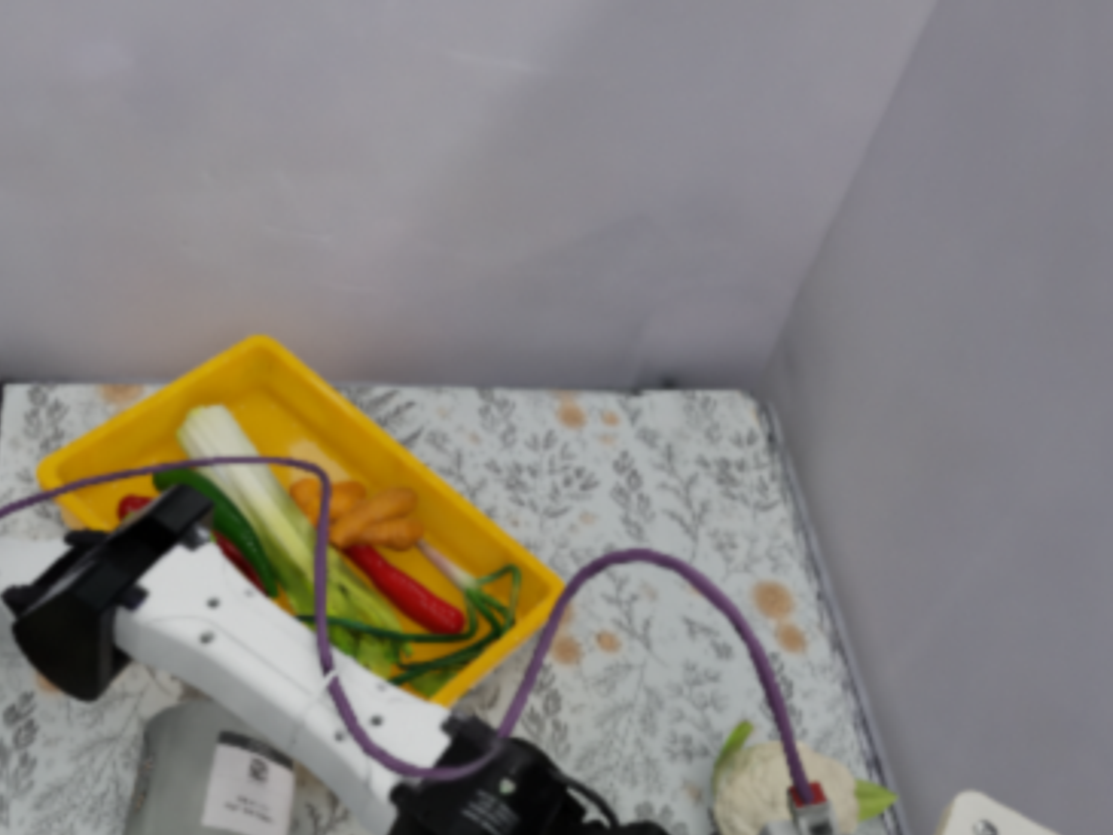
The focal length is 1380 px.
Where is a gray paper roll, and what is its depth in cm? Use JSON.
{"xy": [181, 830], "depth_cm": 90.4}
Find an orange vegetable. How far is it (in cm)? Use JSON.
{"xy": [373, 525], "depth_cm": 115.3}
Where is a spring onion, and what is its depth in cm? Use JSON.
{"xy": [483, 598], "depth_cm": 114.6}
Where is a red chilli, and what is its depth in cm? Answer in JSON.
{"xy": [407, 592], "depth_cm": 112.8}
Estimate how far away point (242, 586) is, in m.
0.724
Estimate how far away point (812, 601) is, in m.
1.229
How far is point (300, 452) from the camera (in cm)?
123.2
